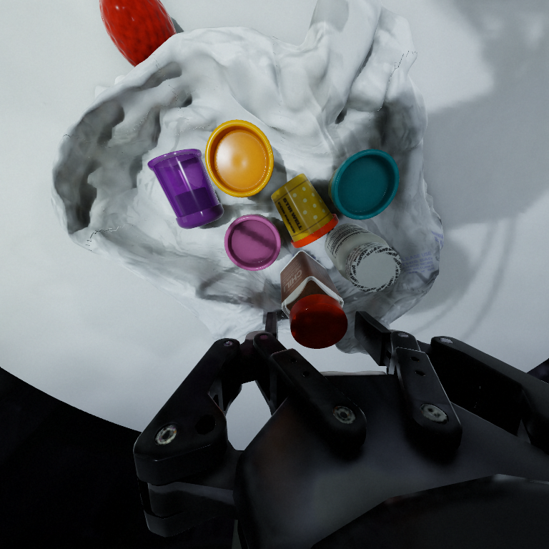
Prompt: Say whether the yellow modeling dough tub @ [304, 206] is located less than 31 centimetres from the camera that shot this.
Response: Yes

Prompt: What's the camera depth reading for the spot at pixel [349, 176]? I need it in cm. No need to be exact.
Response: 15

Prompt: Check whether the distance from the camera to the purple container @ [173, 172] is below 36 centimetres.
Response: Yes

Prompt: Any idea how far the yellow modeling dough tub @ [304, 206] is from the purple container @ [173, 172]? I need it in cm. No need to be exact.
Response: 11

Prompt: Has the spot at pixel [211, 457] got more than 2 centimetres of space between it and the camera?
Response: Yes

Prompt: please estimate depth for the spot at pixel [146, 141]
I need it in cm. No need to be exact.
Response: 16

